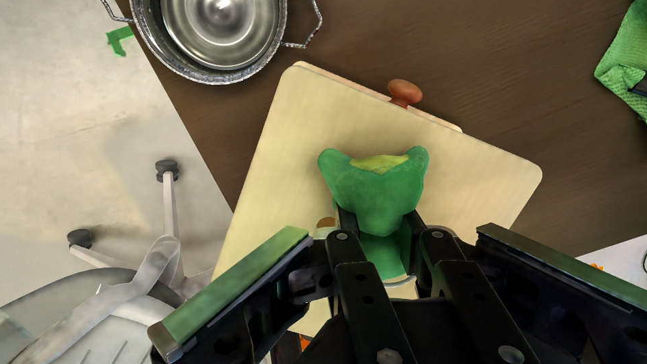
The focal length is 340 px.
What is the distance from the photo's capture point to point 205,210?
1.076 m

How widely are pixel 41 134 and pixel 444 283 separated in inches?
48.22

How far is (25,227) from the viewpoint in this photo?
3.530 feet

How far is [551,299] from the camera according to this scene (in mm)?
103

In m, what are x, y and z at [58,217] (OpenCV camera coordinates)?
(-0.832, 0.112, 1.068)

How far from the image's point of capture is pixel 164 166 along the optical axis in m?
0.957

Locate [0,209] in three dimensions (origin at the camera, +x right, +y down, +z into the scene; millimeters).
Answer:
(-998, 85, 1052)

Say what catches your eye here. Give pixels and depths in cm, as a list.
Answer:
- silver pot (224,31): 24.9 cm
- green plush toy (361,191): 14.2 cm

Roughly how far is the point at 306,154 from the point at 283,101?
29 millimetres

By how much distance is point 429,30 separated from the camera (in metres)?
0.255

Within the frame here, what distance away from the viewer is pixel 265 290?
101 mm

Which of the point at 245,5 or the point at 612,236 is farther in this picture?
the point at 612,236

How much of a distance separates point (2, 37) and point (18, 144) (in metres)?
0.291

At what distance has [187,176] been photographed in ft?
3.388

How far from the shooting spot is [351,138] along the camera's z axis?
6.72 inches

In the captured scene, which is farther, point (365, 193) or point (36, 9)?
point (36, 9)

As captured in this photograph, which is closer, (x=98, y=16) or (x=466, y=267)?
(x=466, y=267)

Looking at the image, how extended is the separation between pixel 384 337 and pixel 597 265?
1498 millimetres
